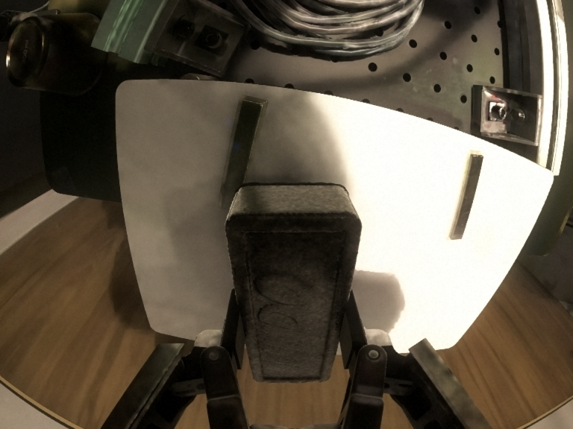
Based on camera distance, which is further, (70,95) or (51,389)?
(51,389)

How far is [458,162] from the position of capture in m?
0.131

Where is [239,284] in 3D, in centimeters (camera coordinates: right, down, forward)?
(-1.9, 2.9, 10.8)

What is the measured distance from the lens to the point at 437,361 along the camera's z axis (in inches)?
3.14

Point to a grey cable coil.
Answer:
[324,47]

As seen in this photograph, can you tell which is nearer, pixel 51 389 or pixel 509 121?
pixel 509 121

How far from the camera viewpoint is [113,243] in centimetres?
51.6

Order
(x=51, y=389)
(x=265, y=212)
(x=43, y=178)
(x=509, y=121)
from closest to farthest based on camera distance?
(x=265, y=212)
(x=509, y=121)
(x=51, y=389)
(x=43, y=178)

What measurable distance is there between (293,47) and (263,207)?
118 millimetres

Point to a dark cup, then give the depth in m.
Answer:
(40, 48), 0.088 m

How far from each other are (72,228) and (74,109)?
0.510 m

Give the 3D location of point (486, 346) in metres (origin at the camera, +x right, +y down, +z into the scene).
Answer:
(0.475, 0.314, 0.457)

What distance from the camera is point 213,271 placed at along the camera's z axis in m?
0.166

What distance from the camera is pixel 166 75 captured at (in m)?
0.149

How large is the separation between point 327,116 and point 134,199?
0.388ft

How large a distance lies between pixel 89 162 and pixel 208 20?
0.152m

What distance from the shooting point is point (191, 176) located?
0.445 ft

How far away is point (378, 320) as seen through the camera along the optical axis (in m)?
0.192

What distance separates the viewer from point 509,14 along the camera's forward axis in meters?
0.114

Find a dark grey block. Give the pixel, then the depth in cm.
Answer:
(287, 258), 10.3 cm
